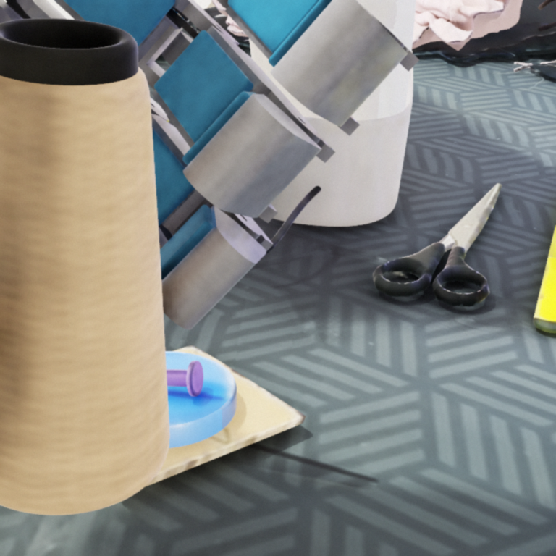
The purple peg seen at x=192, y=373 is at a depth of 32.3 cm.
The image puts the scissors seen at x=423, y=261 at a depth of 44.1 cm.
Point x=225, y=438 is at a depth of 32.0 cm.
From where the picture was taken, point x=403, y=375 is about 37.1 cm away.
Measured from the camera, point x=127, y=338 is 21.0 cm away.
